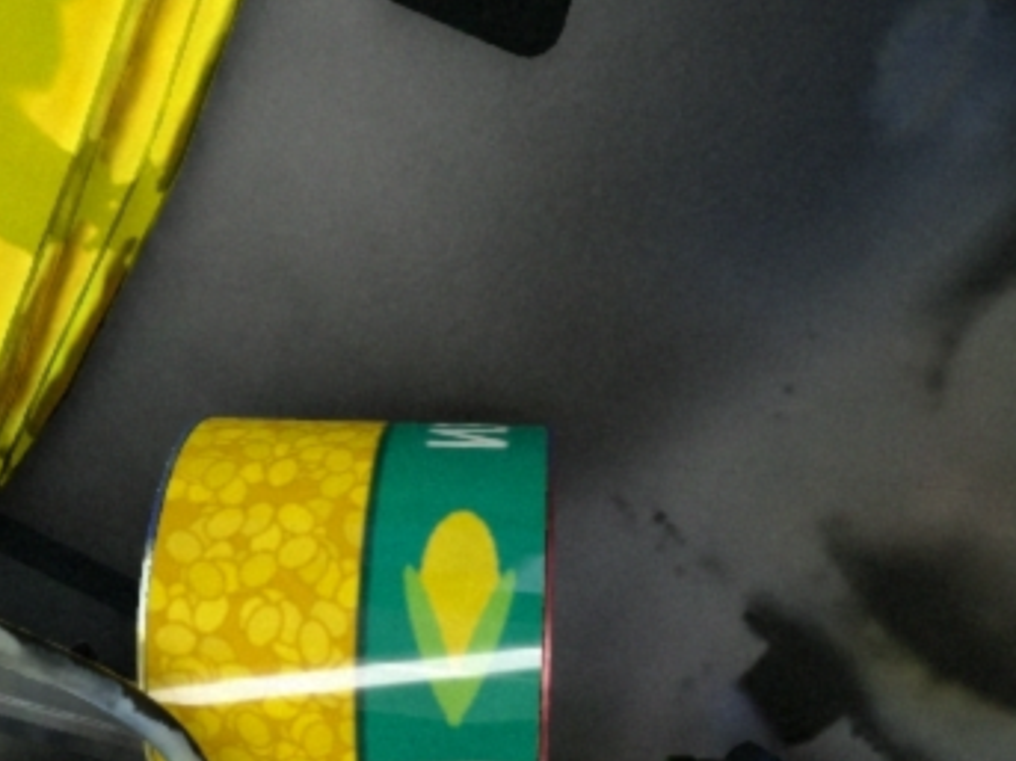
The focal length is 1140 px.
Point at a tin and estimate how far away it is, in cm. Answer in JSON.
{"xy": [324, 679], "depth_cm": 15.1}
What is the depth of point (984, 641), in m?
0.203
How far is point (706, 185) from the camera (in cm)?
17.8
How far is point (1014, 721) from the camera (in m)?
0.209
